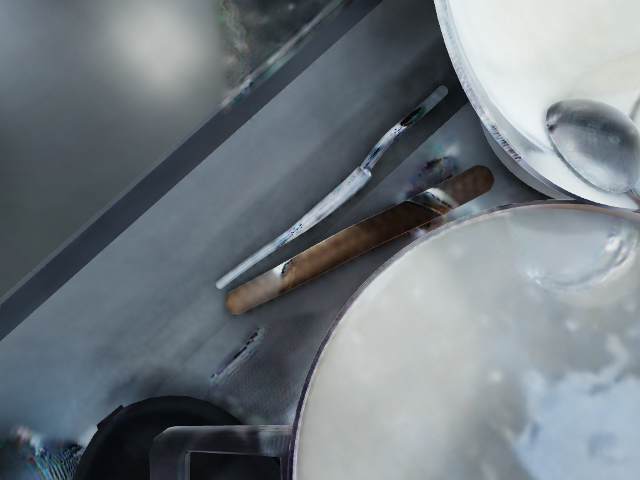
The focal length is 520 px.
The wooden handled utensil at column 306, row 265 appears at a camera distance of 30 cm.
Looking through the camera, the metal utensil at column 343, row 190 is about 31 cm away.
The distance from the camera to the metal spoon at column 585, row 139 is 19 cm.
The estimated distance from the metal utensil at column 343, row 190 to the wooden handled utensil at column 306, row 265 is 5 cm.
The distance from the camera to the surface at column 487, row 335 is 20 cm.
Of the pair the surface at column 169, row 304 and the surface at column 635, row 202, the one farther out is the surface at column 169, row 304.
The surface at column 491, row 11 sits 19 cm from the camera.
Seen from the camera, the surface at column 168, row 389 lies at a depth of 31 cm.
